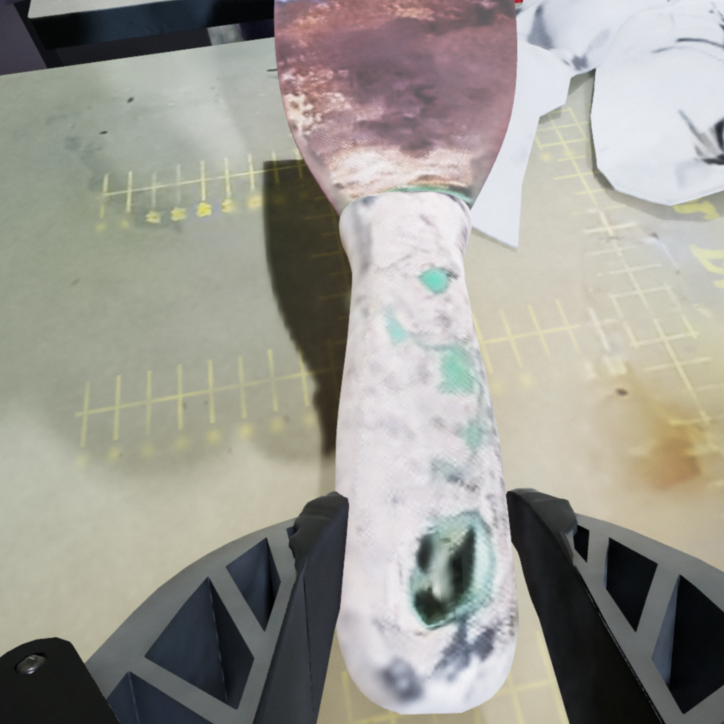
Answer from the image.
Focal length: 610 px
- the white rag @ (713, 44) vs the rusty putty knife @ (426, 570) farther: the white rag
- point (568, 75) vs point (443, 660) farther: point (568, 75)
- point (473, 55) distance from lens: 18.4cm
